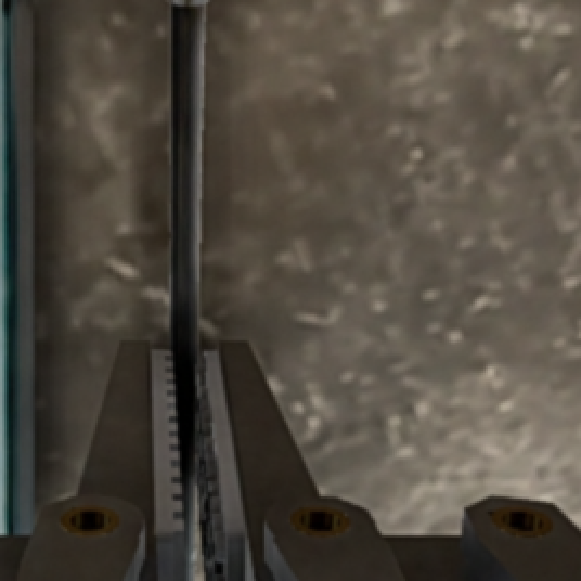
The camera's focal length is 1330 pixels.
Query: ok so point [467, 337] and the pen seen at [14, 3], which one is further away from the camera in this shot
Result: point [467, 337]
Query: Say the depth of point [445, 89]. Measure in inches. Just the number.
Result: 8.2
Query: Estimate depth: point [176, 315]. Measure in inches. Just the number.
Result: 7.5
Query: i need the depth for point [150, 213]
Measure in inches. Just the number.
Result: 8.3
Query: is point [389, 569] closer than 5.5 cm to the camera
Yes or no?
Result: no
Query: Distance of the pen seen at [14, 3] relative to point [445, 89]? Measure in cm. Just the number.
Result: 6.8
